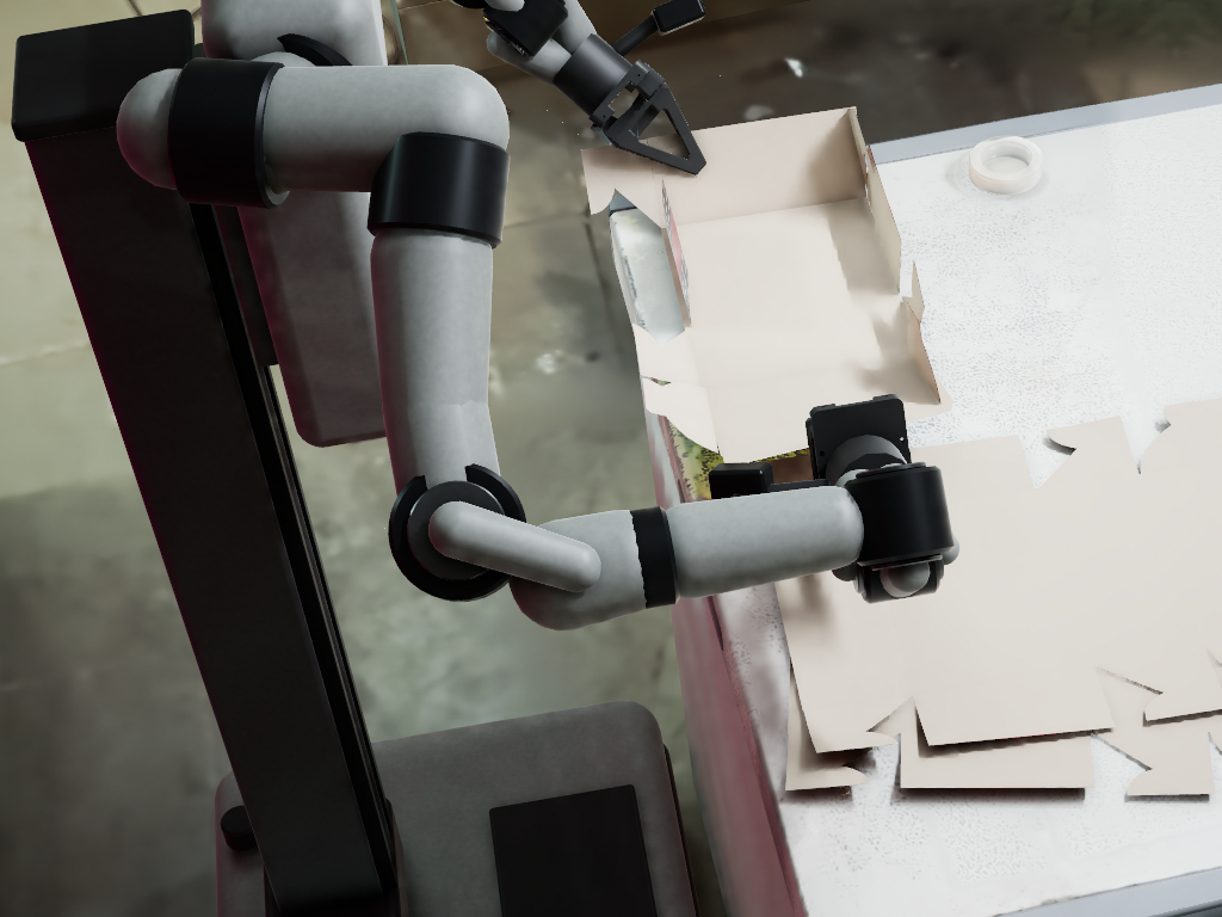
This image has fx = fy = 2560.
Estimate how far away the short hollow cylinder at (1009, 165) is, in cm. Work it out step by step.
Real size: about 6.2 cm
Opposite edges: (969, 165), (1042, 165)
Apparent size = 1042 - 969 = 73 px
Depth = focal length * real size / apparent size = 2560 * 6.2 / 73 = 217.4 cm
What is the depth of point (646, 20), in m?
2.18
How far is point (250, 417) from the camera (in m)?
2.00
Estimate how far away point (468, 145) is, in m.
1.63
